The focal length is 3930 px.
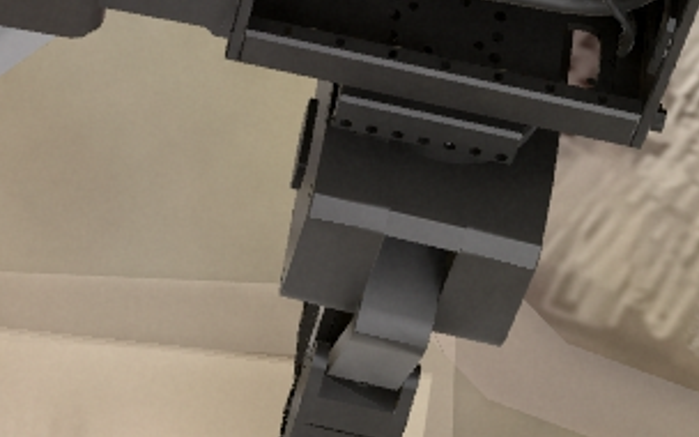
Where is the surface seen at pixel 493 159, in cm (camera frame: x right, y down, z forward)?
(3.2, -1.3, 88.9)

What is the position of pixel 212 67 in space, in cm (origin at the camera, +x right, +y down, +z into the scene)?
(-4.0, -4.4, 115.4)

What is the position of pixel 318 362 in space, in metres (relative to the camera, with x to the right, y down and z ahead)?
(-0.007, 0.035, 0.949)

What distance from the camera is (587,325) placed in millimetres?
1094

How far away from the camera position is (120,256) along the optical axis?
43.93 inches

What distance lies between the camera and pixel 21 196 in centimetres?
112.8

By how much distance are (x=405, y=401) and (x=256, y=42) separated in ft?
0.404

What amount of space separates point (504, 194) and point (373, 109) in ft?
0.124

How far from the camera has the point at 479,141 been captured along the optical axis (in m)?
0.884

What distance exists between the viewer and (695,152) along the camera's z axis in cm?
112.7

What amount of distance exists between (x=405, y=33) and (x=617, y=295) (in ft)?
0.754

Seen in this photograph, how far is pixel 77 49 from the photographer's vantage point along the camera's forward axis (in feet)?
3.801

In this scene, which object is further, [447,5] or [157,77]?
[157,77]

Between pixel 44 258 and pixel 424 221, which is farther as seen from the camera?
pixel 44 258

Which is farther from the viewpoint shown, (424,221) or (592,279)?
(592,279)

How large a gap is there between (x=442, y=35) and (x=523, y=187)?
3.9 cm

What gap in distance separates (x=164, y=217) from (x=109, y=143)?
31mm

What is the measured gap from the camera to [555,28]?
35.26 inches

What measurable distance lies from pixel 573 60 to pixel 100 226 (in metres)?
0.147

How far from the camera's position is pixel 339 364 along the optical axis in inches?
36.97

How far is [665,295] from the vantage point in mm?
1098
